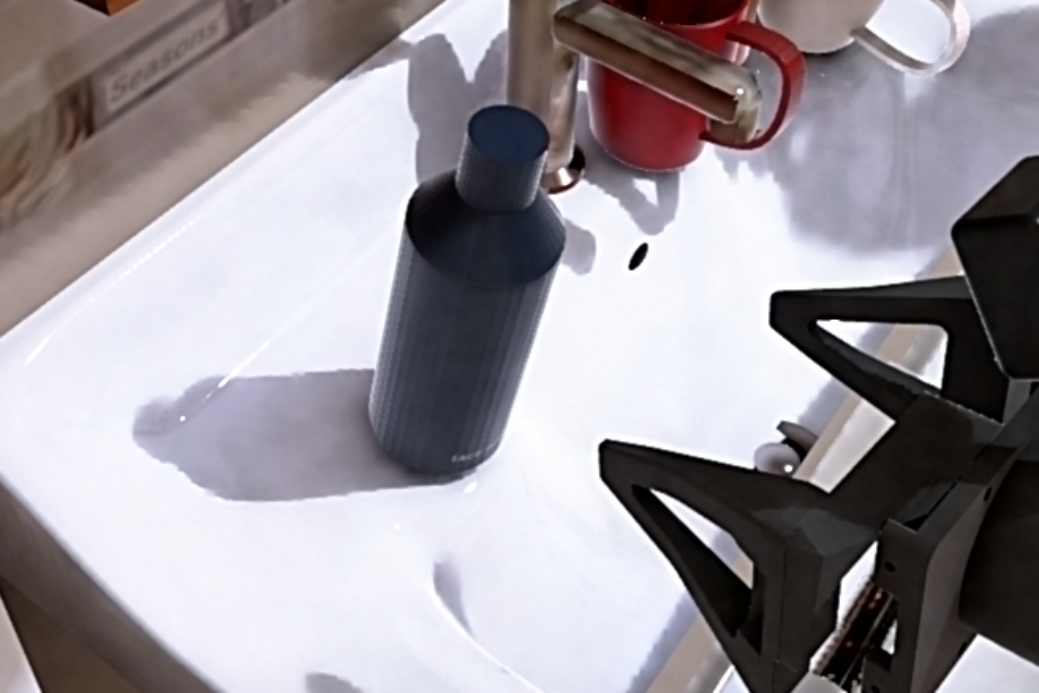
the dark blue bottle at (435, 364)_width: 5.7 cm
true distance the brownish metal tap at (557, 38) to the dark blue bottle at (435, 364): 18.1 cm
